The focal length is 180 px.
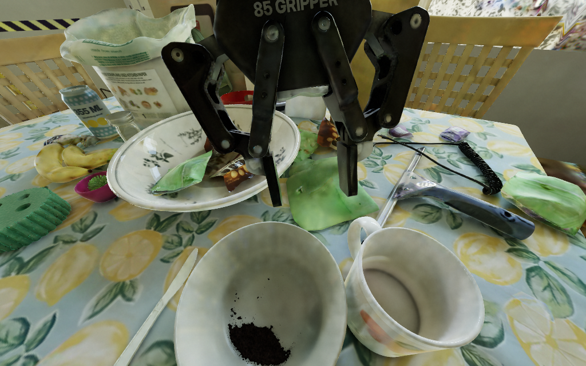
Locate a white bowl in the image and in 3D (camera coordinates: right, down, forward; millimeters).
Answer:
[255, 273], at (-47, 114, 230)

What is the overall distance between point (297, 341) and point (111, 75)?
60.3 cm

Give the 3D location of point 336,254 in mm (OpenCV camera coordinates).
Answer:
(60, 98, 251)

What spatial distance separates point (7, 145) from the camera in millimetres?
497

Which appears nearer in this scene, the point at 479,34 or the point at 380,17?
the point at 380,17

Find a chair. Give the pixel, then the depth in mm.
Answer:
[523,32], 669 mm

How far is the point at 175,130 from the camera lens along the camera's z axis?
421 millimetres

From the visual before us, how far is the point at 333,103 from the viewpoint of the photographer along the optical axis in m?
0.112

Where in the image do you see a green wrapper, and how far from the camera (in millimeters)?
(197,166), 332 millimeters

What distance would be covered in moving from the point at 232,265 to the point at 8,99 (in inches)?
53.00

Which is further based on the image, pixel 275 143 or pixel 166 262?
pixel 275 143

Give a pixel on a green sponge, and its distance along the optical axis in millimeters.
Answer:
[50, 210], 291 millimeters

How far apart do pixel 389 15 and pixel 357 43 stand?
0.023 metres

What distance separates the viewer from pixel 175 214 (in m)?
0.309

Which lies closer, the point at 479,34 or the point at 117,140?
the point at 117,140

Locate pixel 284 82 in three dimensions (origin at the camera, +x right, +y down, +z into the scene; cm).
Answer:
(-0.5, -5.6, 10.1)

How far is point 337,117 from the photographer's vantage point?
0.119 m

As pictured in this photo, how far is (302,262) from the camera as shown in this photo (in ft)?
0.737

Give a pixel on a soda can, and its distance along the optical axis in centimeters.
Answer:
(79, 105), 44.0 centimeters

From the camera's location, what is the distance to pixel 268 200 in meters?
0.325

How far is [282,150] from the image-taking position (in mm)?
382

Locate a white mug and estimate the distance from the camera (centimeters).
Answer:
(427, 300), 17.8 centimeters

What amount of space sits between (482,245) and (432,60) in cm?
90.4
